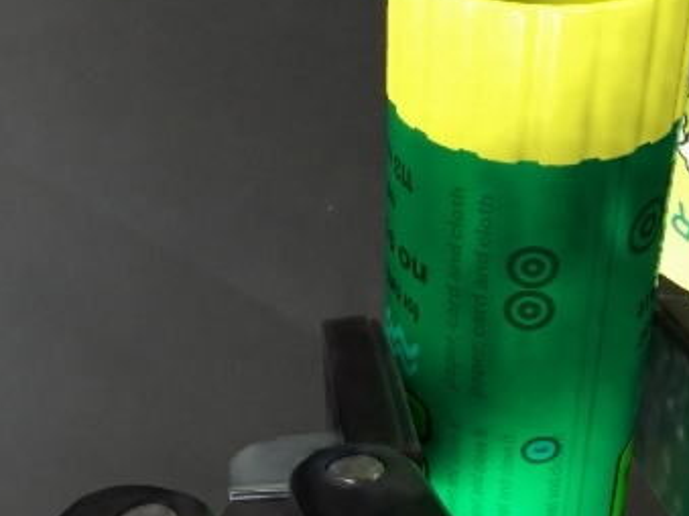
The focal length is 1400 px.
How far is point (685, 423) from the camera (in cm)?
14.9
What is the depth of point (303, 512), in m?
0.12
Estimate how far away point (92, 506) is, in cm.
11.9
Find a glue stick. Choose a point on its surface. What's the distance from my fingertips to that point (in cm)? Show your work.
Where the fingertips would meet: at (506, 382), depth ≈ 16.9 cm
Glue stick: at (549, 88), depth ≈ 12.6 cm
Ahead = object depth − fingertip depth = 12.6 − 16.9 = -4.3 cm
Right of the fingertips ≈ -0.5 cm
Down from the fingertips ≈ -3.1 cm
Straight-line distance = √(ahead² + right² + down²) = √((-4.3)² + (-0.5)² + (-3.1)²) = 5.3 cm
